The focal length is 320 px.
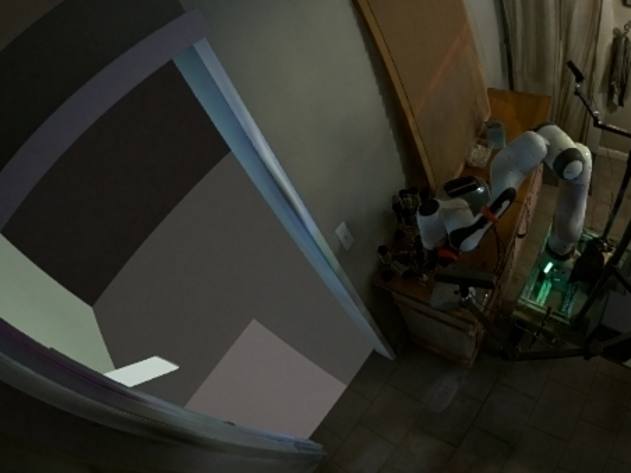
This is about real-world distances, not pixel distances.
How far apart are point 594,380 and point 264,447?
1.917 metres

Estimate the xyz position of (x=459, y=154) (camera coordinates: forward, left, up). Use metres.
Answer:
(1.526, -0.756, 0.434)

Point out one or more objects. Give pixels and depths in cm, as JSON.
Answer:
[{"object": "large rectangular panel", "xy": [434, 36], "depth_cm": 116.0}]

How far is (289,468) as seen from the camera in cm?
145.0

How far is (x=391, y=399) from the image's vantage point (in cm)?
182.0

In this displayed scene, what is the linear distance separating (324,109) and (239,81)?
0.321 meters

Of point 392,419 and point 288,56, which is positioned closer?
point 288,56

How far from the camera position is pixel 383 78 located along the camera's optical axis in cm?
109.3

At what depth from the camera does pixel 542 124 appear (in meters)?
0.750

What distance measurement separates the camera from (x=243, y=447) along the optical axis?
1.070 meters

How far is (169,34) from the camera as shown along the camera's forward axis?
0.514 m

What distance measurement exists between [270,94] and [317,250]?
1.783 ft

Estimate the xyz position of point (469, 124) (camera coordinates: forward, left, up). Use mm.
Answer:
(1552, -846, 619)

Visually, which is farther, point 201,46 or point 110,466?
point 110,466

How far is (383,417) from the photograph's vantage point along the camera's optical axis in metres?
1.764

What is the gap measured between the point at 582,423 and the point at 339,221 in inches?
73.18

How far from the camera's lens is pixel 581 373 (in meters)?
1.352
